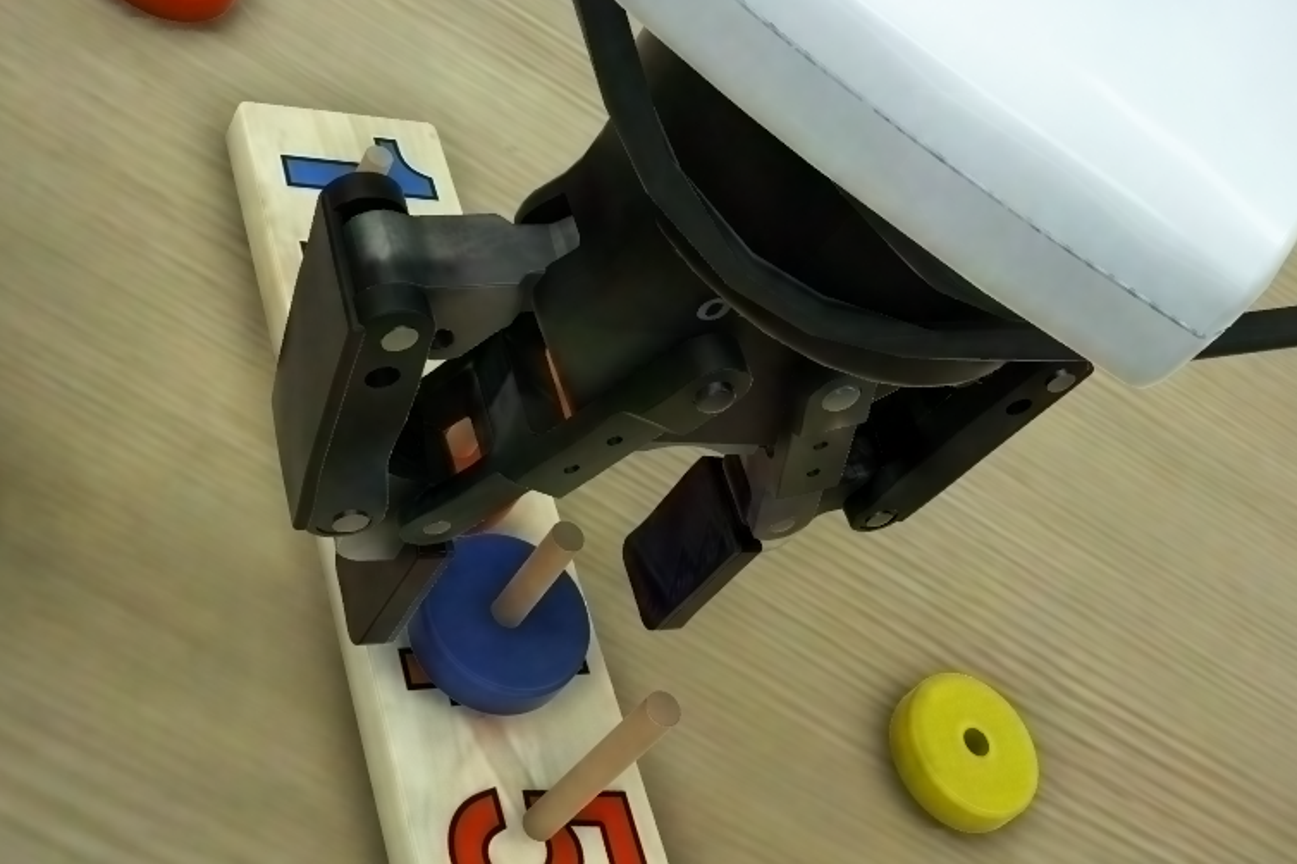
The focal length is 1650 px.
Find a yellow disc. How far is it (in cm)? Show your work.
Location: (952, 740)
Edge pixels: (915, 688), (1012, 818)
Span in pixels = √((1012 − 915)² + (818 − 688)²) = 162 px
Actual span ≈ 3.7 cm
Depth = focal length × actual span ÷ span in pixels = 1650 × 3.7 ÷ 162 = 37.7 cm
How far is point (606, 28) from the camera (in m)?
0.18
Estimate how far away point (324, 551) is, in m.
0.35
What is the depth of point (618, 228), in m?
0.23
